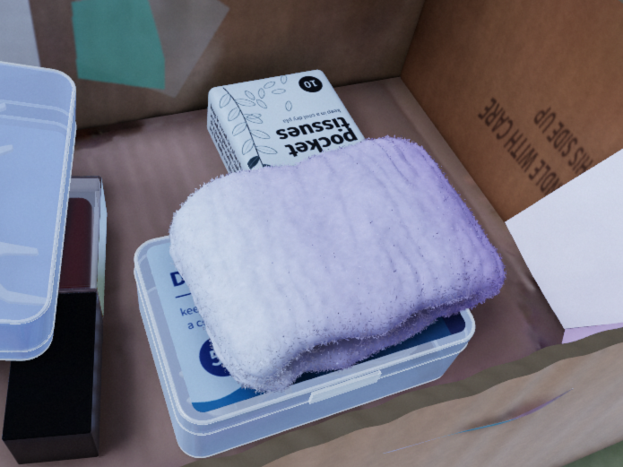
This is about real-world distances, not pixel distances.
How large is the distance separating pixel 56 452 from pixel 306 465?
95 mm

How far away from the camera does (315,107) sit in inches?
9.43

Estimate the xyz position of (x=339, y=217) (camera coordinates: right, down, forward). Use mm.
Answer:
(7, -4, 165)

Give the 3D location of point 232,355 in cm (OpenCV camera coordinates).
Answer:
(-1.8, 2.8, 15.1)

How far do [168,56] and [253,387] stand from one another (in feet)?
0.443

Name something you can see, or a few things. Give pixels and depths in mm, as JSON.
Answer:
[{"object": "fuzzy lavender cloth", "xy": [272, 295], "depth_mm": 151}]

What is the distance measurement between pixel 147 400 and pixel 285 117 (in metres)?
0.106

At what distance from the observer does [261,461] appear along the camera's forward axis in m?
0.094

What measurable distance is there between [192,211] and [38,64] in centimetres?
9.5

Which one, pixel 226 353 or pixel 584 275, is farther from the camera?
pixel 584 275

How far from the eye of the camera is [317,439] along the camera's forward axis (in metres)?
0.097

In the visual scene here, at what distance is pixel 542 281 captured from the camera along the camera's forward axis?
8.60 inches

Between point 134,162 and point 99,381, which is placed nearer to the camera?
point 99,381

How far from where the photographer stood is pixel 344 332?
5.98 inches

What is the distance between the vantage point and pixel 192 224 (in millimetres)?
163

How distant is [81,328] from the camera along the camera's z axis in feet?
0.581

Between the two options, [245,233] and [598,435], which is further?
[598,435]

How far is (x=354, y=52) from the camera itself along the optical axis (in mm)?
270
